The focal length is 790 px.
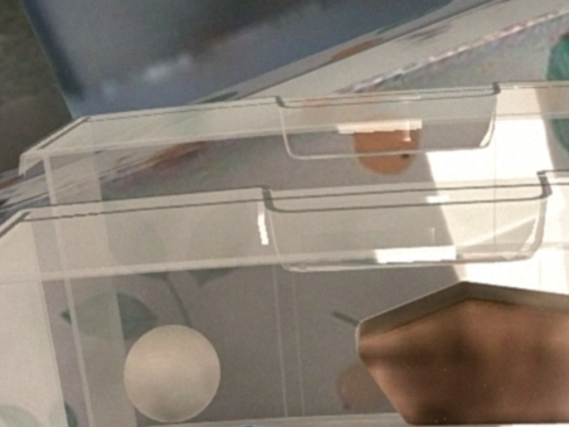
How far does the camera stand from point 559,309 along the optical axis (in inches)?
7.76

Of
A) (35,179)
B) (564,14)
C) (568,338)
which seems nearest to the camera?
(568,338)

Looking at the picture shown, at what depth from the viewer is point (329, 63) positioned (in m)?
0.316

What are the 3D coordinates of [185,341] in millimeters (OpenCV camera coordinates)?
(-25, 33, 203)

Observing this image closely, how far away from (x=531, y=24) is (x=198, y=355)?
0.152m

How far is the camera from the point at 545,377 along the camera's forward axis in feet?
0.658

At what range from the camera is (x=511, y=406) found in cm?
20.4

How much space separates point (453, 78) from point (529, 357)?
0.103 meters

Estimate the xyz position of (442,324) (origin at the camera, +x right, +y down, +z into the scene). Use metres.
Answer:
(0.039, 0.028, 0.198)

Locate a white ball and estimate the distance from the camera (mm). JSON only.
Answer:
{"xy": [169, 377], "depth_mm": 198}

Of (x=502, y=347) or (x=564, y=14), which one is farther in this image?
(x=564, y=14)

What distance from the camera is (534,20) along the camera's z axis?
0.257m

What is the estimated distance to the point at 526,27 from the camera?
0.257 meters

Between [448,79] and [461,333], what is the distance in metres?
0.099

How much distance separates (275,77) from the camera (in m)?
0.344

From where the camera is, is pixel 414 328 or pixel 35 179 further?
pixel 35 179

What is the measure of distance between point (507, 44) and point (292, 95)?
76 millimetres

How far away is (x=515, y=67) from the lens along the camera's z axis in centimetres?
26.1

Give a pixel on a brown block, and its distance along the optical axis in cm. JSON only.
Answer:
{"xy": [534, 334], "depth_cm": 19.7}
